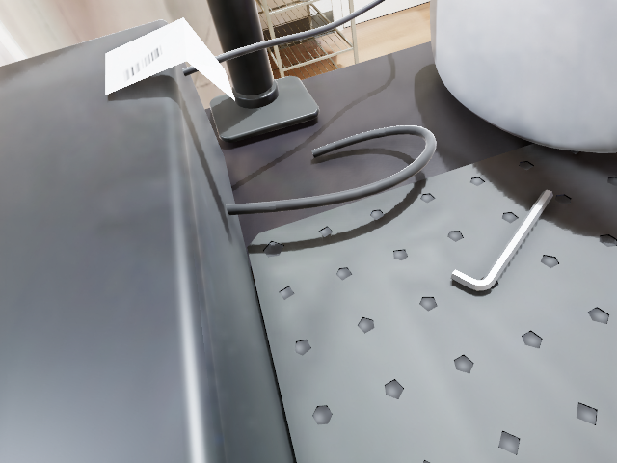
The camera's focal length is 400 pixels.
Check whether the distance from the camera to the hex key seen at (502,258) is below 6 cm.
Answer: nope
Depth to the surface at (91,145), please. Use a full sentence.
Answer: From where the picture was taken, the surface at (91,145) is about 12.4 cm away.
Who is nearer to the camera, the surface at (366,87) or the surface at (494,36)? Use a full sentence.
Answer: In the depth comparison of the surface at (366,87) and the surface at (494,36), the closer one is the surface at (494,36).
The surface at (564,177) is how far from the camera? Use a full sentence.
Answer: The surface at (564,177) appears at a camera distance of 18.1 cm.
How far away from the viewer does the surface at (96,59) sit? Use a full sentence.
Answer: The range from the camera to the surface at (96,59) is 16.9 cm.
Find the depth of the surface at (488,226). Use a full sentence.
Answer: From the viewpoint of this photo, the surface at (488,226) is 17.0 cm away.
